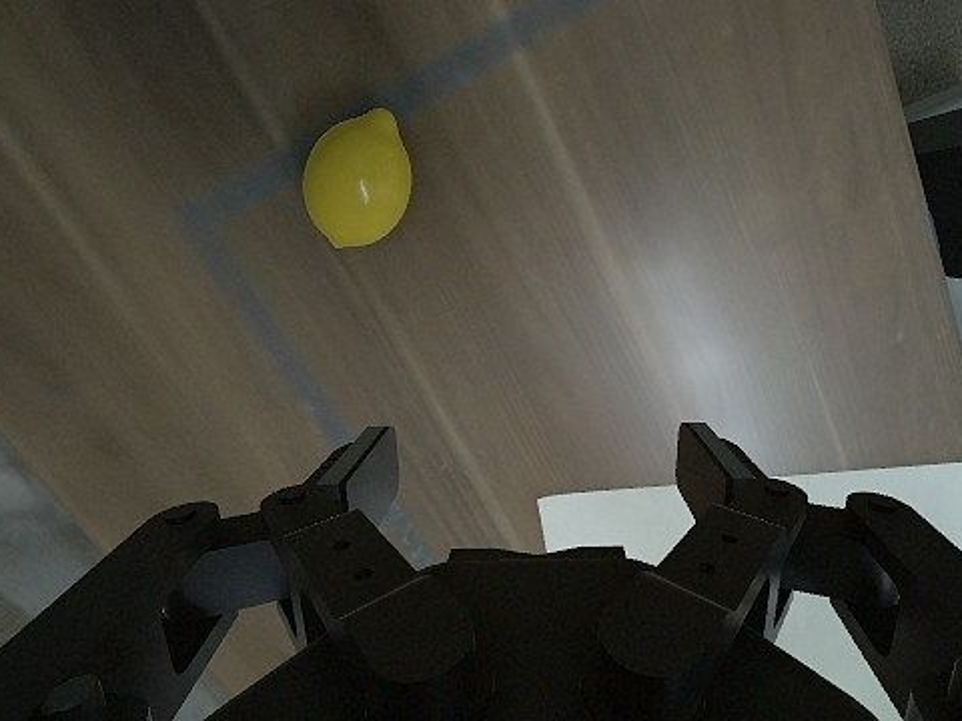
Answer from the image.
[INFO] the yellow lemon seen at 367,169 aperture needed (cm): 6.6
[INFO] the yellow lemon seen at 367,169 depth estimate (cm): 28.1
